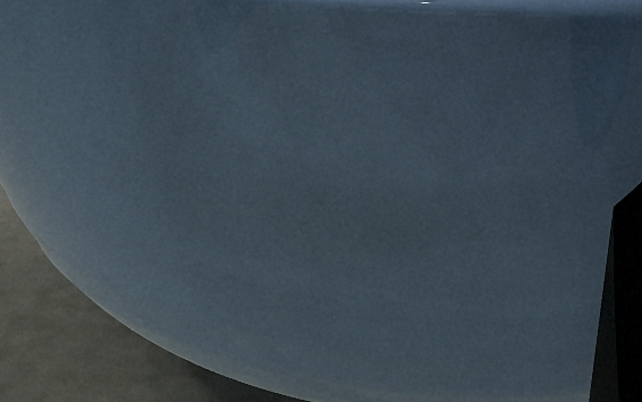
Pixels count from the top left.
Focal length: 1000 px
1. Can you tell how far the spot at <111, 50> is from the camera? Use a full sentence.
The camera sees the spot at <111, 50> at a depth of 119 mm.
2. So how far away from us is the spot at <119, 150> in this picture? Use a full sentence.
From the look of it, the spot at <119, 150> is 128 mm from the camera.
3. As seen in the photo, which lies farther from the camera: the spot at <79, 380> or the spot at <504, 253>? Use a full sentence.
Looking at the spot at <79, 380> and the spot at <504, 253>, the one further back is the spot at <79, 380>.
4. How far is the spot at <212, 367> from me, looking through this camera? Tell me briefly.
The spot at <212, 367> sits 159 mm from the camera.
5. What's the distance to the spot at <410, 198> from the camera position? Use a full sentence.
Seen from the camera, the spot at <410, 198> lies at a depth of 118 mm.
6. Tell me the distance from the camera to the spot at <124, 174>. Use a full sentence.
The spot at <124, 174> has a depth from the camera of 131 mm.
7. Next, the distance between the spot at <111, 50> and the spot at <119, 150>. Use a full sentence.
The distance separating the spot at <111, 50> and the spot at <119, 150> is roughly 15 mm.
